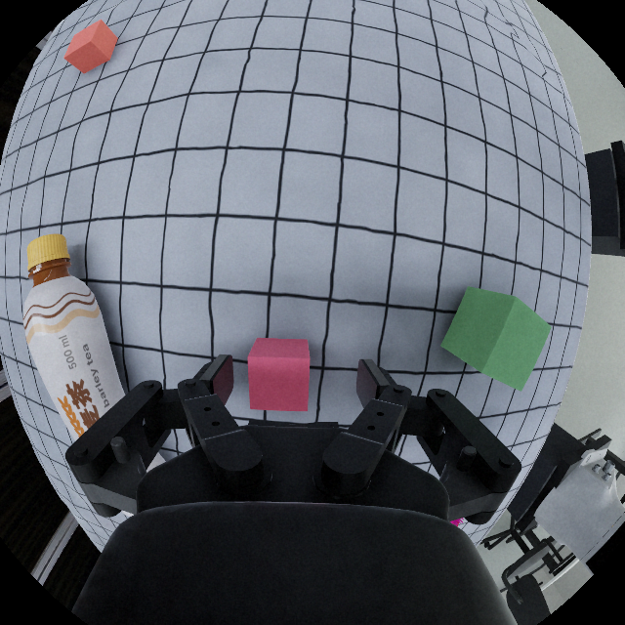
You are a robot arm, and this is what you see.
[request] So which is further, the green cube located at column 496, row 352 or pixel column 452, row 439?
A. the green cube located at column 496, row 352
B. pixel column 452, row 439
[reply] A.
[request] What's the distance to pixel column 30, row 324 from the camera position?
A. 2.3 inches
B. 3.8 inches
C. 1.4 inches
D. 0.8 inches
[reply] B.
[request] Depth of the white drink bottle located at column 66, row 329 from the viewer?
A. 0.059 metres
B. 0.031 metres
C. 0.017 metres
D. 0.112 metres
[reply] D.
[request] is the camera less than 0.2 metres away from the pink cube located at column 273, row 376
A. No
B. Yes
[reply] B.
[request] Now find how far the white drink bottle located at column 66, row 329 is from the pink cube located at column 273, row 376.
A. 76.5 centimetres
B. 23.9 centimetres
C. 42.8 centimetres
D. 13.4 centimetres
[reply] D.
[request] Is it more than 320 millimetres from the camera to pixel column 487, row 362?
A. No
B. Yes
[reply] A.
